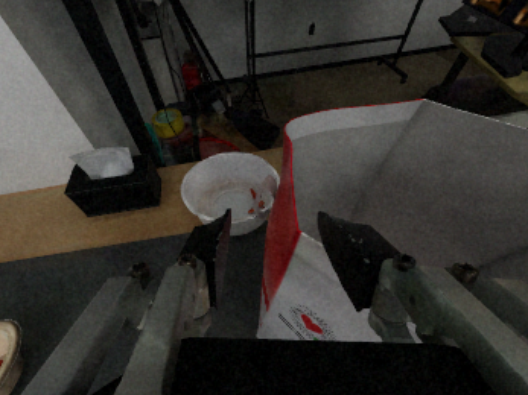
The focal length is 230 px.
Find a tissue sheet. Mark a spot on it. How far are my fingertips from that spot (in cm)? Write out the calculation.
Where the fingertips would meet: pixel (274, 216), depth: about 13.2 cm
Tissue sheet: pixel (111, 166), depth: about 58.6 cm
Forward = object depth - fingertip depth = 58.6 - 13.2 = 45.4 cm
Right of the fingertips: about -34.6 cm
Down from the fingertips: about -14.6 cm
Distance = sqrt(forward^2 + right^2 + down^2) = sqrt(45.4^2 + (-34.6)^2 + (-14.6)^2) = 58.9 cm
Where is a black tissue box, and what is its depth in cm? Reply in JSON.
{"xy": [93, 193], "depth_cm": 57.9}
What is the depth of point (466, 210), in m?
0.318
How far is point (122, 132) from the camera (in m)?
0.884
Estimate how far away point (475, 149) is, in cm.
24.8
